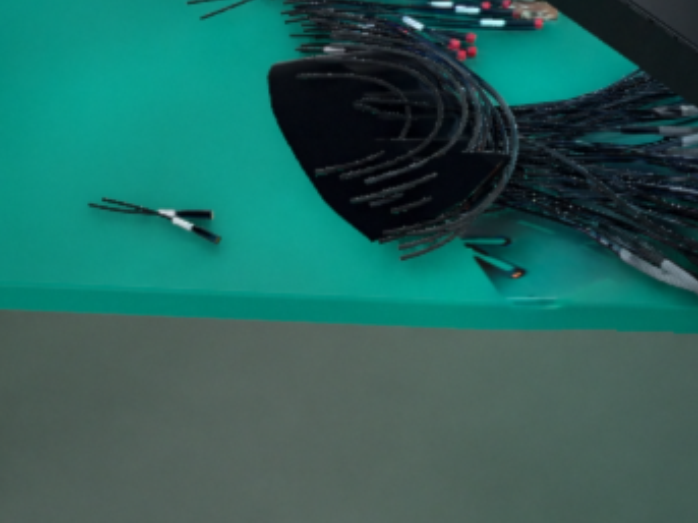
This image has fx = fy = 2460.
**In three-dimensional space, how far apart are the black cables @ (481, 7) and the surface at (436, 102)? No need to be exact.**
0.2 m

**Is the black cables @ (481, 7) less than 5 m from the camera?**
Yes

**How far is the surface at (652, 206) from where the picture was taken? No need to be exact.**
2.0 m

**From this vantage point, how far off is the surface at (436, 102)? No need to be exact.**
2.1 m

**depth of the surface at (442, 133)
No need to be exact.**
2.1 m

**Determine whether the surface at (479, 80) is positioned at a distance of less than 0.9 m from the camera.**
No

